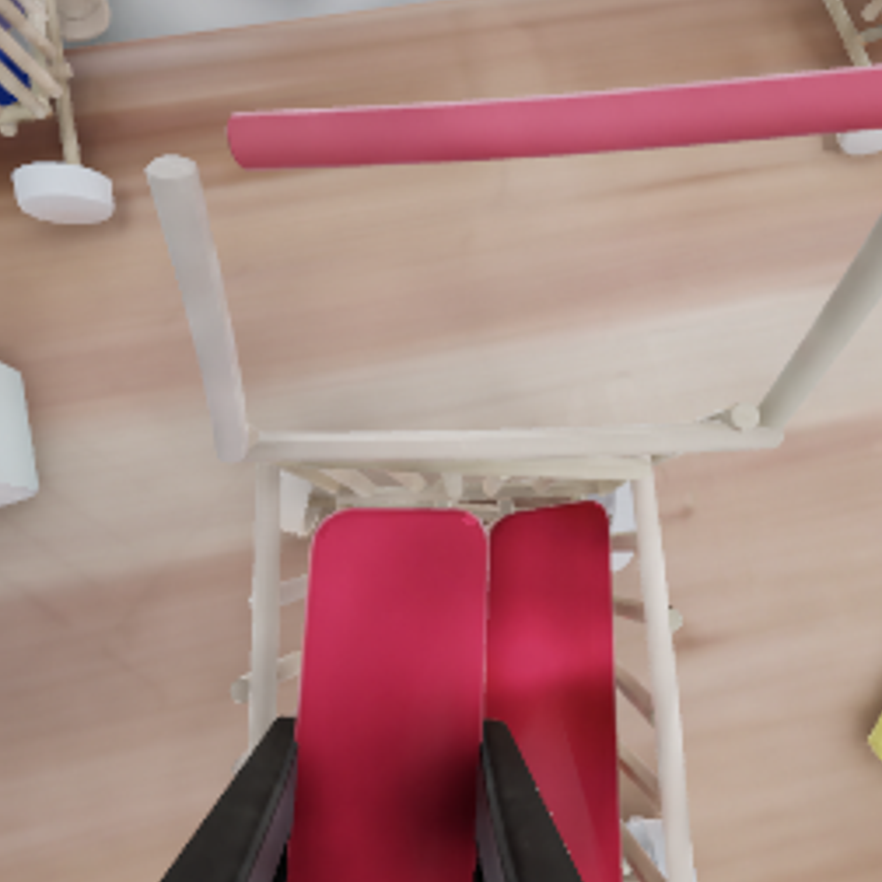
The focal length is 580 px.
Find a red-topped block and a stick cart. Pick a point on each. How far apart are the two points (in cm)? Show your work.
Red-topped block: at (386, 691), depth ≈ 8.4 cm
Stick cart: at (656, 841), depth ≈ 16.8 cm
Gap in the image plane ≈ 10.7 cm
Depth gap = 16.8 - 8.4 = 8.4 cm
Total distance = √(gap in the image plane² + depth gap²) = √(10.7² + 8.4²) = 13.6 cm
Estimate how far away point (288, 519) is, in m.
0.182
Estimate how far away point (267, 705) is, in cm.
10.9
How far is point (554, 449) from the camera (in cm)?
9.3
